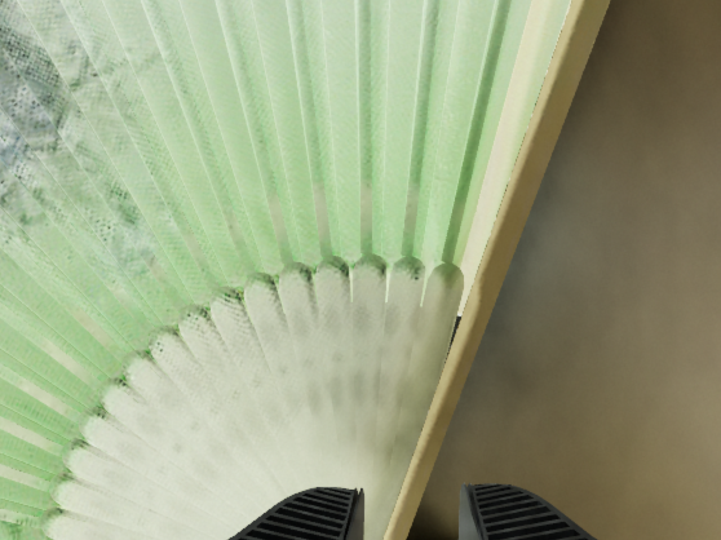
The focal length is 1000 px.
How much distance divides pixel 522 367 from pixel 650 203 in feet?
0.190

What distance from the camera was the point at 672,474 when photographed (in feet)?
0.946

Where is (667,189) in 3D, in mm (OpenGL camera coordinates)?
(84, 22, -272)

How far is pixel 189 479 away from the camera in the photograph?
0.883 feet

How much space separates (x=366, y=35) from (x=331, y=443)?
0.342 feet

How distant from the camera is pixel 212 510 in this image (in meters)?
0.269

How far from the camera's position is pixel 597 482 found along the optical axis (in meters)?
0.289

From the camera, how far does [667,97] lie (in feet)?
0.875

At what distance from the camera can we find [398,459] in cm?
25.7

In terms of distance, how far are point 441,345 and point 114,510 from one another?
0.098 meters

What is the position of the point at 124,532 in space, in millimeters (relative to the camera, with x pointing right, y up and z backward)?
(-62, -69, -274)

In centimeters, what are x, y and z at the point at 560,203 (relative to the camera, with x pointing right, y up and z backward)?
(5.5, 1.8, -27.3)

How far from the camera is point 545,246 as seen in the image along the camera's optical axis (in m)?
0.275

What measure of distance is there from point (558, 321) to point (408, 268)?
5.3 centimetres

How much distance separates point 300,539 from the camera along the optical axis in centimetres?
18.2

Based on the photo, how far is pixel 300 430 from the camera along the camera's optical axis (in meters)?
0.262
